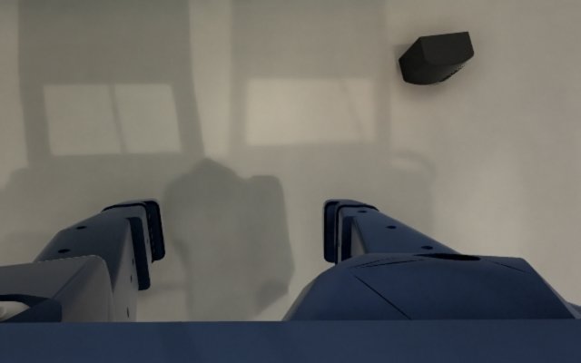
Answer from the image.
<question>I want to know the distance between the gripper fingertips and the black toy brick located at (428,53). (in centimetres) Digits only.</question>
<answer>7.7</answer>
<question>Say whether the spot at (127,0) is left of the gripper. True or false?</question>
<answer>true</answer>
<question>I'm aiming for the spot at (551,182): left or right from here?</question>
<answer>right</answer>
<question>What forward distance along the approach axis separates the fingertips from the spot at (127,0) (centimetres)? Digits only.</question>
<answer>6.1</answer>
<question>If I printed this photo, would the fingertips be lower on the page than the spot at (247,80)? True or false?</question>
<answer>true</answer>
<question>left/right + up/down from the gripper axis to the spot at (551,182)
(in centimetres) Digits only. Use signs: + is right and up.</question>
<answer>(9.1, -1.3)</answer>
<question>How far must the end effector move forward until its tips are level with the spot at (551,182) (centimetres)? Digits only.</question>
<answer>5.9</answer>
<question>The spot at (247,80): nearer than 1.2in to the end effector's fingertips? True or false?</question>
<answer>false</answer>
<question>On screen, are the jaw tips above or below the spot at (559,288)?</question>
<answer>above</answer>
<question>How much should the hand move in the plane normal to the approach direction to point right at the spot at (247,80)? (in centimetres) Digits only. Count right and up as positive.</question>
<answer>(-0.5, 2.0)</answer>
